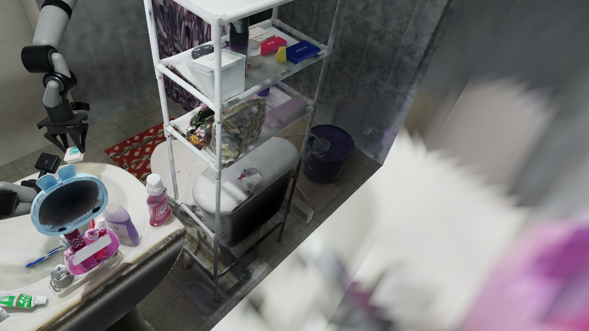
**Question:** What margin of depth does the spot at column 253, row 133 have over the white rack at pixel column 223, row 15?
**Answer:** ~37.2 centimeters.

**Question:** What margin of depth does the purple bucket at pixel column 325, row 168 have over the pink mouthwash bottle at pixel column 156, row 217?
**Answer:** ~119.7 centimeters.

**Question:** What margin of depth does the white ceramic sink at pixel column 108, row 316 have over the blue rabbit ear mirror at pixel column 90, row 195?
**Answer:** ~28.1 centimeters.

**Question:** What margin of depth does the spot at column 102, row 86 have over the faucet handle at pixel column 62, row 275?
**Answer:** ~144.9 centimeters.

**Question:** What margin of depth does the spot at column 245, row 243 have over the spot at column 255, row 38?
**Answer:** ~56.3 centimeters.

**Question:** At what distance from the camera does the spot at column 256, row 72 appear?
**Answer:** ~101.3 centimeters.

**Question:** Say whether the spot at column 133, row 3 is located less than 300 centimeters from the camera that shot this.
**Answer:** Yes.

